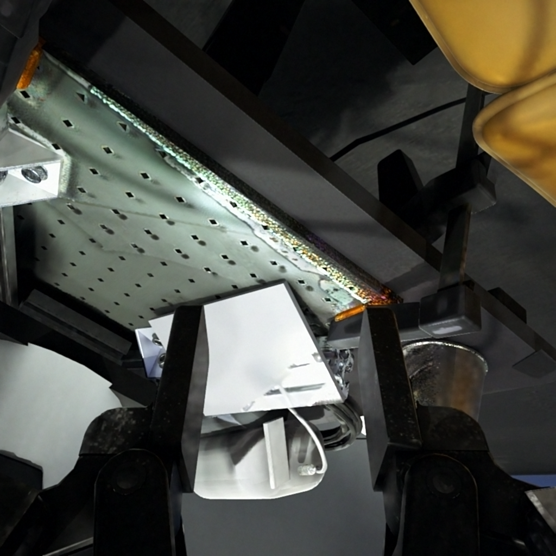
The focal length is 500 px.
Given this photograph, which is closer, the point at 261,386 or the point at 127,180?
the point at 127,180

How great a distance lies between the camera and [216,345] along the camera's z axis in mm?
416

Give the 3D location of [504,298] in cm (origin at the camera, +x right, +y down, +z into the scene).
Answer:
(16.9, 1.5, 37.5)

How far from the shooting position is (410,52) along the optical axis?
906 millimetres

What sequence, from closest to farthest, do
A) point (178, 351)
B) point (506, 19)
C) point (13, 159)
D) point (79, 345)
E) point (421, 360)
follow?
point (178, 351)
point (506, 19)
point (13, 159)
point (421, 360)
point (79, 345)

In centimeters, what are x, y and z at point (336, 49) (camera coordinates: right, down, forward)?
(12.1, -46.9, 103.2)

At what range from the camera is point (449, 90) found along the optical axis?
40.98 inches

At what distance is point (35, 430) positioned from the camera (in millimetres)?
401

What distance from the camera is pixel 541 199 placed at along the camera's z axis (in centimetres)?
120.1

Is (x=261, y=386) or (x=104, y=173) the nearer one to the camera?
(x=104, y=173)

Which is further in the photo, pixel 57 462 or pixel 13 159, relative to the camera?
pixel 57 462

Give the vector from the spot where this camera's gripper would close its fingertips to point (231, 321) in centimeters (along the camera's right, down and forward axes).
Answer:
(-3.8, 2.1, 26.7)

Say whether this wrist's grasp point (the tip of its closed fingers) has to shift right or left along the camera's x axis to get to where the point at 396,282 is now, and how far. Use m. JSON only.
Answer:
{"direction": "right", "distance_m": 0.080}

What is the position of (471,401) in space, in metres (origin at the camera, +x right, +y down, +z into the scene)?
(0.141, 0.090, 0.368)

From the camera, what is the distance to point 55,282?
45.5 cm

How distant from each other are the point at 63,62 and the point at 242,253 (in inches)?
6.10

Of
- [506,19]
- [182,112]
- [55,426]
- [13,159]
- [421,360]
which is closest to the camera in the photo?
[506,19]

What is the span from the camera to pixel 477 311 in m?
0.283

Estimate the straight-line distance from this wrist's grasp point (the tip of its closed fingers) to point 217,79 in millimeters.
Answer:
176

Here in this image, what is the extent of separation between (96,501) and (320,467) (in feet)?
1.490

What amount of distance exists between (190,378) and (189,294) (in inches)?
12.28

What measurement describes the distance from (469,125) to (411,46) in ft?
1.970

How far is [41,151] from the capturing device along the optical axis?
12.12 inches

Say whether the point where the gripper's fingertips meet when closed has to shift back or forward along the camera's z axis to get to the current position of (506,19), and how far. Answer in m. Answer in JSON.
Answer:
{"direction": "forward", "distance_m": 0.098}

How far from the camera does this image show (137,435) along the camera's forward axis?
3.78 inches

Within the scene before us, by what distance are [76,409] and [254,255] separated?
216mm

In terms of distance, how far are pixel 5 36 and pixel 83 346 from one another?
0.296 m
